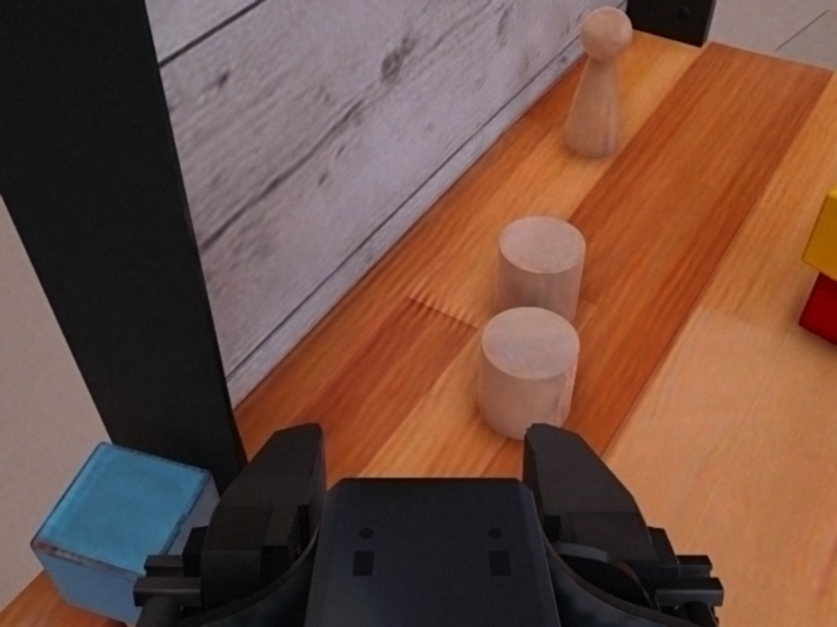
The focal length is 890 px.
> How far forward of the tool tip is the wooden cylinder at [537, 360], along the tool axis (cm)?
7 cm.
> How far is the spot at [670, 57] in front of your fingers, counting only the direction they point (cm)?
28 cm.
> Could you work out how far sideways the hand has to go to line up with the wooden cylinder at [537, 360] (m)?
Right by 0.03 m.
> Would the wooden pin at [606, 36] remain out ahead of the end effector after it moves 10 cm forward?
Yes.
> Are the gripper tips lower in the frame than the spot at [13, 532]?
No.
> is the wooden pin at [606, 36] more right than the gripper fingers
Yes.
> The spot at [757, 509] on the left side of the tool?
No.
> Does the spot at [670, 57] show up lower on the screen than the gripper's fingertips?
No.
